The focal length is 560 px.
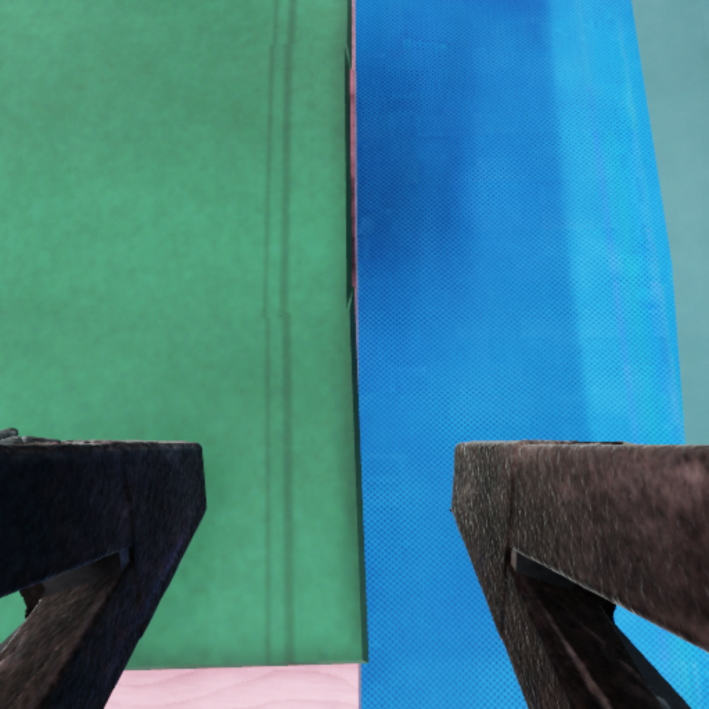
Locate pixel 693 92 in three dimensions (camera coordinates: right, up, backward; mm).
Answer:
(139, 108, -232)

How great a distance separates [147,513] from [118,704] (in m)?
0.07

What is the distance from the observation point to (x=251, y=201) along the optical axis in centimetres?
13.0

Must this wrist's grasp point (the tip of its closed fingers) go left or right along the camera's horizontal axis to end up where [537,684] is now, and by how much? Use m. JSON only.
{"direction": "right", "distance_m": 0.024}

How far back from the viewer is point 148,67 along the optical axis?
5.51 inches

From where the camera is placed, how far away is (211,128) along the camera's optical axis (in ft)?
0.44

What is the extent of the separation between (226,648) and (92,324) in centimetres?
7.3

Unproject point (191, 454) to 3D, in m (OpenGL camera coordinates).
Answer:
(-0.024, -0.015, -0.084)

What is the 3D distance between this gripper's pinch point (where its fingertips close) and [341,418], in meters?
0.03

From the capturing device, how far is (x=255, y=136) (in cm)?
13.4

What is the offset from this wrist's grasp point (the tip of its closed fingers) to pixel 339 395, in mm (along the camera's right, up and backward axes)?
(3, 7, -29)

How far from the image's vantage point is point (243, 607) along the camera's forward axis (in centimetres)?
11.0

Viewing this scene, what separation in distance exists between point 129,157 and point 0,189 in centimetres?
3.1

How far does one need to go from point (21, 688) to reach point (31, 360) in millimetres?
86

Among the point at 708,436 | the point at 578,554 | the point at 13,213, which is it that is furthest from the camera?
the point at 708,436

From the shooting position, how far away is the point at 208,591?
11.1 cm

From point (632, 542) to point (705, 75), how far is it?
0.26m

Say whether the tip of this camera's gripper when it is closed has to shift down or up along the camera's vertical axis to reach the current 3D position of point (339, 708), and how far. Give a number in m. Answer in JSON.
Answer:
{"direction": "down", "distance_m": 0.053}

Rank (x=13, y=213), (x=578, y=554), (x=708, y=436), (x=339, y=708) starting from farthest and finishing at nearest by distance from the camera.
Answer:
(x=708, y=436) > (x=13, y=213) > (x=339, y=708) > (x=578, y=554)

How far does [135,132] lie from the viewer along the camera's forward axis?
0.445ft

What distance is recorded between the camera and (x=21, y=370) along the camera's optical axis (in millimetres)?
123

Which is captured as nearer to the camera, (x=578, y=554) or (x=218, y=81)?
(x=578, y=554)

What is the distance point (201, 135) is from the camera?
5.31 inches

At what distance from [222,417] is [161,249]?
0.136 ft

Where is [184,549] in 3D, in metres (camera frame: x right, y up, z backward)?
(-0.025, -0.028, -0.082)

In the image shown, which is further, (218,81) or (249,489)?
(218,81)

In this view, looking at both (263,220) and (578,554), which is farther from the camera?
(263,220)
